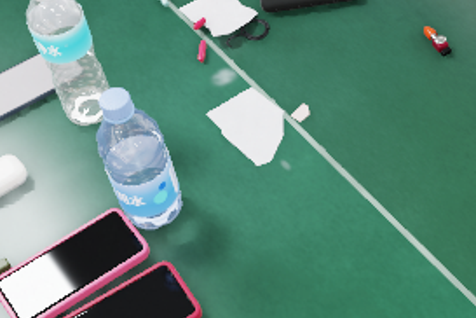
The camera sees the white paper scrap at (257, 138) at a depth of 1122 mm.
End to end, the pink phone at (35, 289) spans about 160 mm.
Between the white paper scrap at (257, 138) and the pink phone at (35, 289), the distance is 310 mm.
